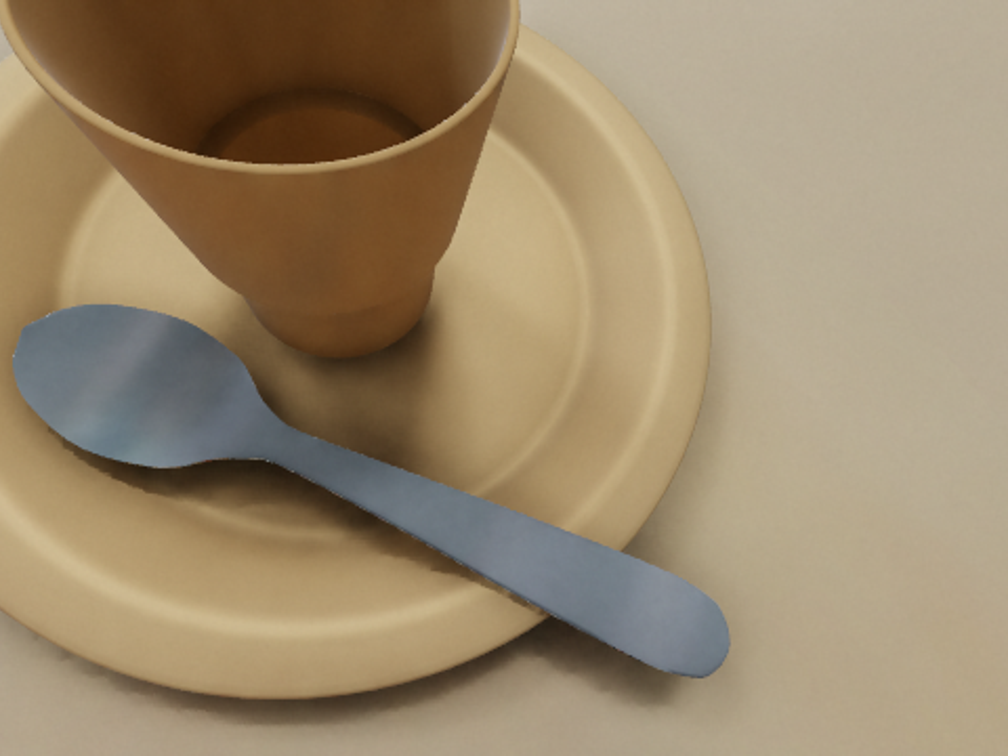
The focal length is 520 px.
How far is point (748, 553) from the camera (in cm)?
11.8
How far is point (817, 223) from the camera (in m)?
0.15
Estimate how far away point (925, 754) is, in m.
0.11
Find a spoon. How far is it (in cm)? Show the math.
Pixel: (160, 408)
Edge pixels: (19, 341), (720, 608)
Span in pixels = √((720 − 19)² + (608 − 341)²) = 750 px
True span ≈ 13.9 cm
Distance from the camera = focal length × true span / span in pixels = 520 × 13.9 / 750 = 9.6 cm
